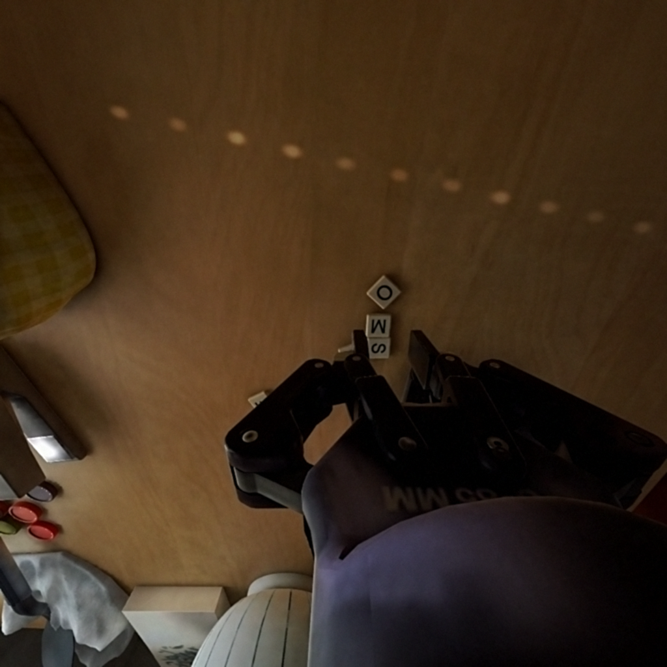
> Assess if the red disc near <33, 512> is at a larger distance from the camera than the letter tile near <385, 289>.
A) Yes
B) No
A
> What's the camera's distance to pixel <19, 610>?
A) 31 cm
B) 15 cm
A
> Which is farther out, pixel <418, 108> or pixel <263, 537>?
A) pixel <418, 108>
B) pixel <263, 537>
B
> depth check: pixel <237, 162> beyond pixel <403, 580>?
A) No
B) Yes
B
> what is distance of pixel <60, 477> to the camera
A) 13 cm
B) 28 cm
B
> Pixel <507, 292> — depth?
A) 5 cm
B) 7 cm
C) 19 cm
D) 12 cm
C
